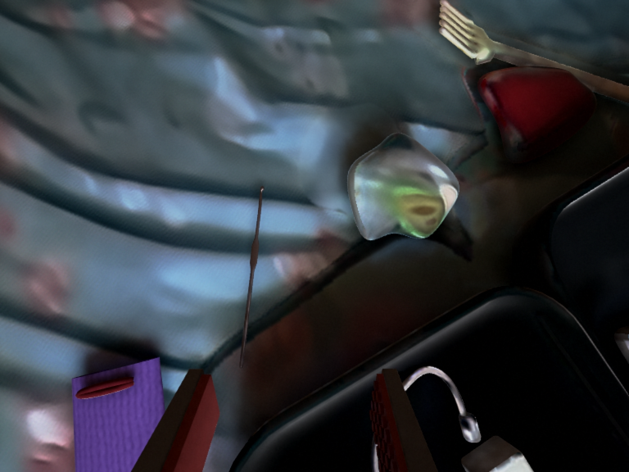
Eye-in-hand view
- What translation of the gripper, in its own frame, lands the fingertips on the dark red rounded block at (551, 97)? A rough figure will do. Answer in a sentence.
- Using the gripper's own axes, the move from the fingertips to the dark red rounded block at (551, 97) is 20 cm to the right, 10 cm up and 19 cm forward.
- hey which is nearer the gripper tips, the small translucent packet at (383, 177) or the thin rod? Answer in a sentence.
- The answer is the thin rod.
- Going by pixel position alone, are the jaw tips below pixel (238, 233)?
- Yes.
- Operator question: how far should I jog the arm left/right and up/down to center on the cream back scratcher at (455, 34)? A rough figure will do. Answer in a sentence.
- Adjust 14 cm to the right and 15 cm up.
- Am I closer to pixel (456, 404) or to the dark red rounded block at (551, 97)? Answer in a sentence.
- Pretty sure it's pixel (456, 404).
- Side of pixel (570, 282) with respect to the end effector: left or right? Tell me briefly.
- My answer: right.
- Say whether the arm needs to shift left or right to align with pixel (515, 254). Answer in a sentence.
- For pixel (515, 254), it's right.
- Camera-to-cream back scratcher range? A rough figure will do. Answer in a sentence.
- It's roughly 26 cm from the lens.
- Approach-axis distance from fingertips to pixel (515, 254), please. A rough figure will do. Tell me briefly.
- About 11 cm along the axis.
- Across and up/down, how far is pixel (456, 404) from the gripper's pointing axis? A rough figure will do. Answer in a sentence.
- Aligning the claw with pixel (456, 404) in the end effector's frame takes 10 cm to the right and 9 cm down.
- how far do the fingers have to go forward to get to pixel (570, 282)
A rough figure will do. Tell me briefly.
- 10 cm or so.
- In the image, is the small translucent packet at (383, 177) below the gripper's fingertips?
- No.
